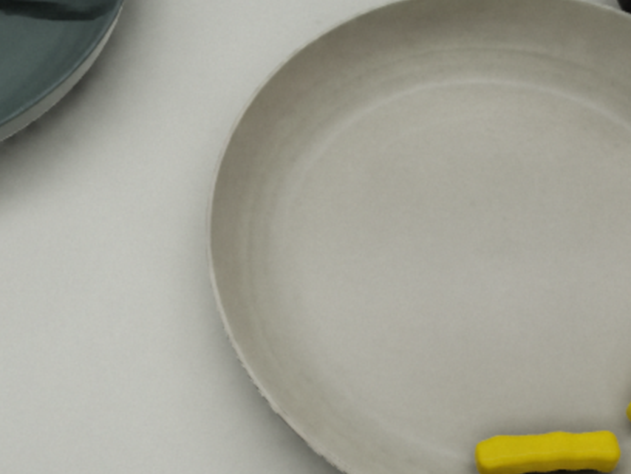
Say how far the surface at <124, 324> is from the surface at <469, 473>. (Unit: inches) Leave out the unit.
6.0
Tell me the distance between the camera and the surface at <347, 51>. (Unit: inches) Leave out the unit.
18.4
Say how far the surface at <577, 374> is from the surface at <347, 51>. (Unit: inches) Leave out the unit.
7.0
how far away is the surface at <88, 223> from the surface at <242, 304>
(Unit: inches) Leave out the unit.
3.5
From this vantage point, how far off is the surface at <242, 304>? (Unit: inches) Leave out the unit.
16.1
